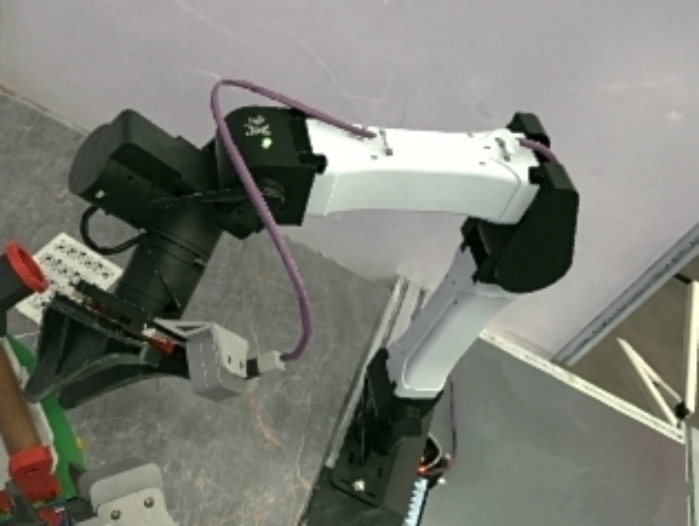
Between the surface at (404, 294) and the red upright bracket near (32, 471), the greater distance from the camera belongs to the surface at (404, 294).
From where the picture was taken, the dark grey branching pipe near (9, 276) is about 22.2 in away.
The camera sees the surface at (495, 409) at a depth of 40.3 in.
